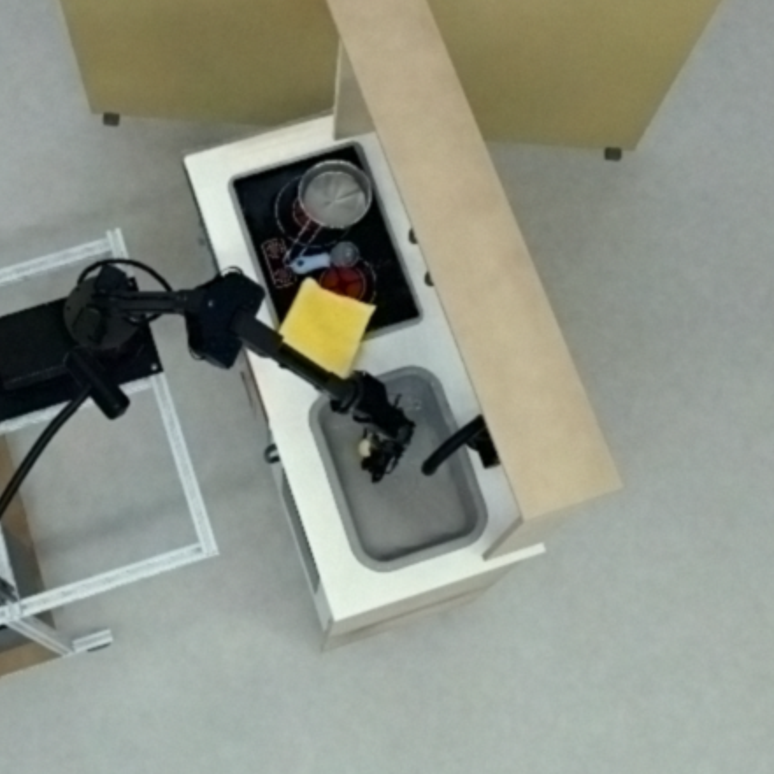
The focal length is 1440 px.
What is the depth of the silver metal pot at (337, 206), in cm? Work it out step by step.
Actual size ≈ 8.0 cm
Opposite edges: (300, 182), (333, 231)
Size in pixels = √((333 − 300)² + (231 − 182)²) = 59 px
Depth = focal length × actual size ÷ size in pixels = 1440 × 8.0 ÷ 59 = 195.3 cm
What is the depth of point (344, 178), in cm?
198.7
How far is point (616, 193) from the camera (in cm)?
271.9
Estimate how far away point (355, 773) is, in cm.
237.2
